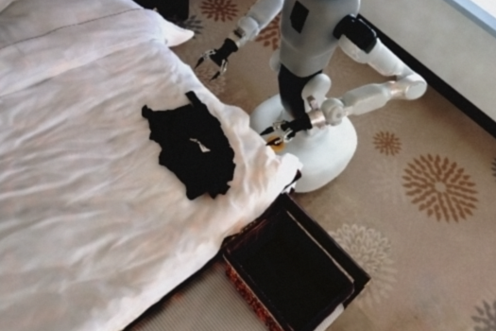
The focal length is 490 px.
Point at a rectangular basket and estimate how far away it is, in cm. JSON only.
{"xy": [280, 283], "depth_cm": 197.0}
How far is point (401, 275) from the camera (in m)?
2.577
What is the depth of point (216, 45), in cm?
330.2
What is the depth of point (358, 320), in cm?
240.3
